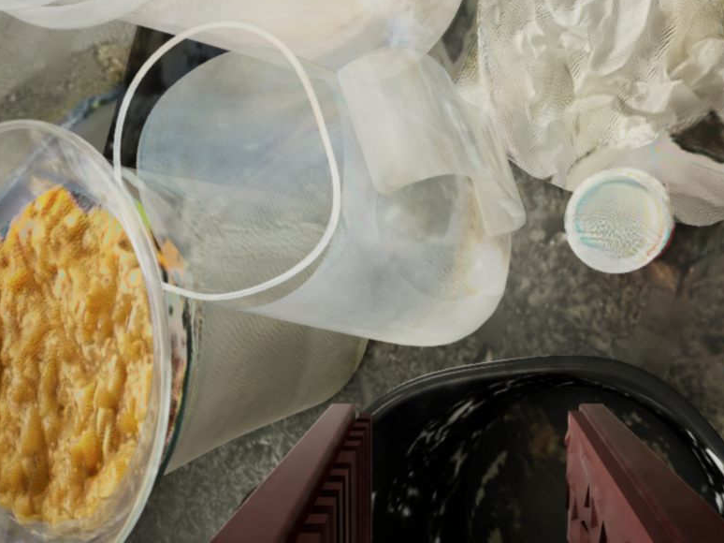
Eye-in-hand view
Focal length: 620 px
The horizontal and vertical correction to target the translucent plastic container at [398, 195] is 2.5 centimeters to the left and 5.3 centimeters up.
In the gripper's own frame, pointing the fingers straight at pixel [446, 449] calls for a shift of 0.6 centimeters to the left and 9.7 centimeters down.
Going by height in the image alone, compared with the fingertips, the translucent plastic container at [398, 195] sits higher.
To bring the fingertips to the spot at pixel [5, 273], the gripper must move 23.8 centimeters to the left, 1.5 centimeters up and 22.5 centimeters forward.
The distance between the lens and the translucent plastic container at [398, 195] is 26.2 centimeters.
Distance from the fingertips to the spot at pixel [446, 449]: 29.3 centimeters.
